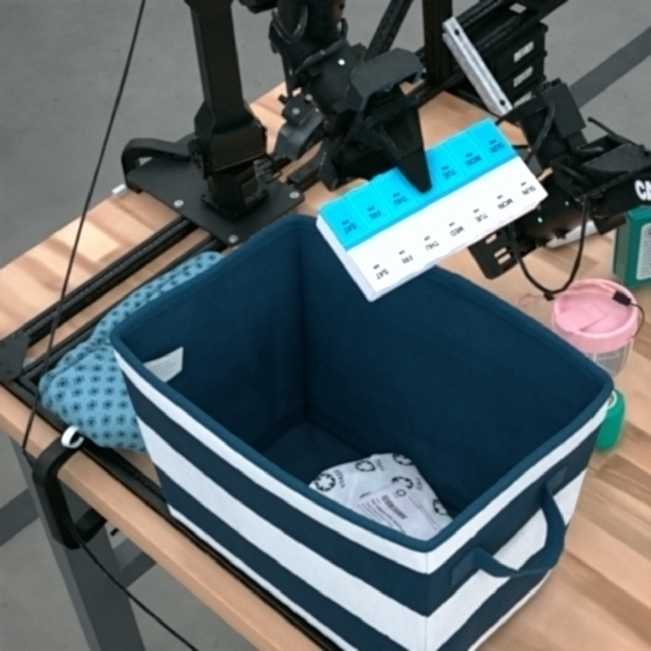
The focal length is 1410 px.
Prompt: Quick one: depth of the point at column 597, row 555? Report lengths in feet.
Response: 4.6

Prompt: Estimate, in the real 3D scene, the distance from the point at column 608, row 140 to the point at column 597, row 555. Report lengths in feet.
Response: 1.4

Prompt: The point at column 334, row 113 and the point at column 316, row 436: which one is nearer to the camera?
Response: point at column 334, row 113

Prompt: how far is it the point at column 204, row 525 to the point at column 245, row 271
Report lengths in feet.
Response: 0.8

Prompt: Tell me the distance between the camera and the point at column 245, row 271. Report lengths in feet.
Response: 4.6

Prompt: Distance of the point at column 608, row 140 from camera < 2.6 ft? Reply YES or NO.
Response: NO.

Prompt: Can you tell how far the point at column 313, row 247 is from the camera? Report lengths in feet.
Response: 4.7

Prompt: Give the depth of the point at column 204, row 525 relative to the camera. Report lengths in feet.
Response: 4.6

